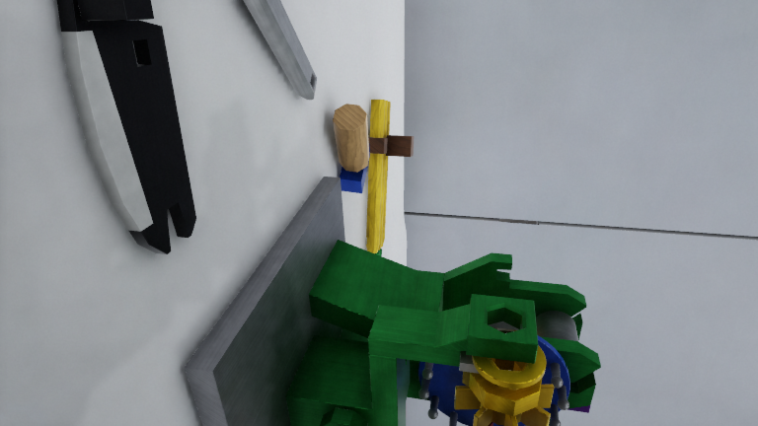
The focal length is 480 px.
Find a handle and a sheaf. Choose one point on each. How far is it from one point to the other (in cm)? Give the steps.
Handle: at (352, 179), depth ≈ 29.9 cm
Sheaf: at (380, 141), depth ≈ 37.1 cm
Gap across the image ≈ 3.8 cm
Depth gap = 37.1 - 29.9 = 7.2 cm
Straight-line distance = √(gap across the image² + depth gap²) = √(3.8² + 7.2²) = 8.1 cm
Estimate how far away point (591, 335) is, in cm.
63.8
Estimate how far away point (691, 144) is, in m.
0.51
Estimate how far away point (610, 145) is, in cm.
53.1
